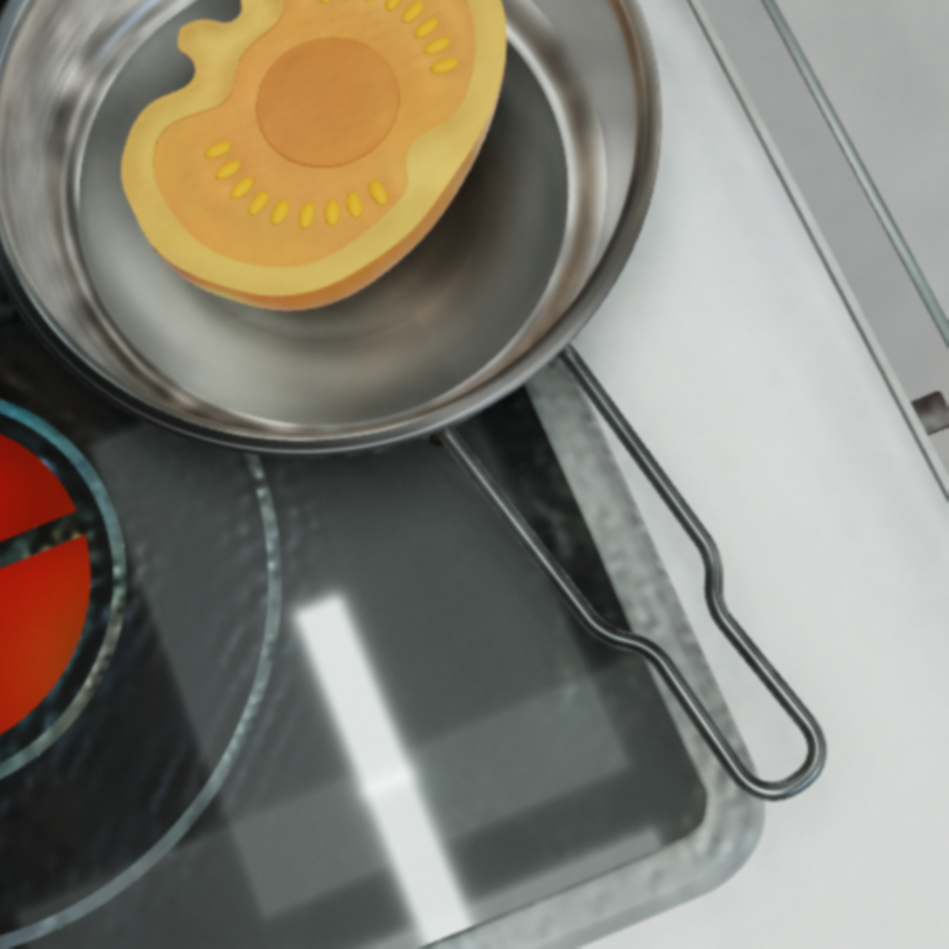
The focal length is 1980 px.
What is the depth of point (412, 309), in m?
0.30
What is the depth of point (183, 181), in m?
0.27
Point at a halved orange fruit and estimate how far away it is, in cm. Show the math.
Pixel: (394, 126)
Opposite edges: (177, 39), (464, 180)
Apparent span = sqrt((464 - 177)^2 + (180 - 39)^2) = 320 px
True span: about 4.7 cm
Distance from the camera = focal length * true span / apparent span = 1980 * 4.7 / 320 = 29.1 cm
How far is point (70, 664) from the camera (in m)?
0.29
